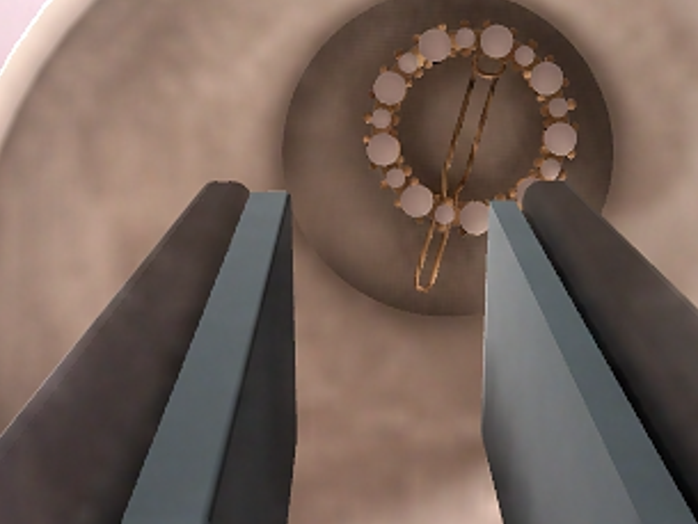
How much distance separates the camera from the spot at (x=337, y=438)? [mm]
130

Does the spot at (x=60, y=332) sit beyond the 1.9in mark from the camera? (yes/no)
yes

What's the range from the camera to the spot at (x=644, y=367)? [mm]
44

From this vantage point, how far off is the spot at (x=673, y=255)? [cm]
13.1

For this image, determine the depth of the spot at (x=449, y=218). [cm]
17.1

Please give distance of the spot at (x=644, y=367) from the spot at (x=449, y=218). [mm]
128

